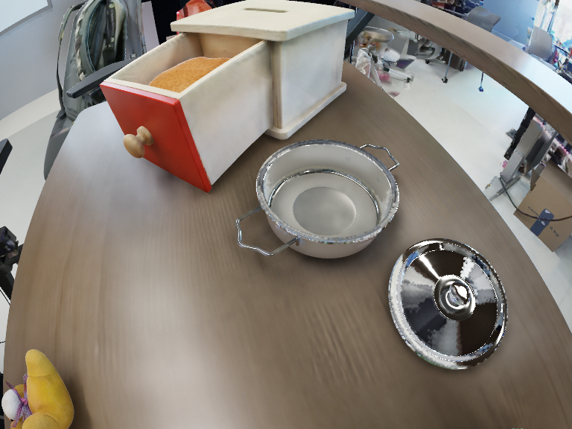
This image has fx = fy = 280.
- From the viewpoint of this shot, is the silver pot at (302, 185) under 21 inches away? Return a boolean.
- True
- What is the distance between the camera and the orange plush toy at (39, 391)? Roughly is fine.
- Roughly 4 inches from the viewpoint.
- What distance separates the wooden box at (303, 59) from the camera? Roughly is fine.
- Its depth is about 9 inches.
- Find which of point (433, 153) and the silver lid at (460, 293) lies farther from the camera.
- Probably point (433, 153).
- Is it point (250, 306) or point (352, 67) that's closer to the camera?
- Should be point (250, 306).
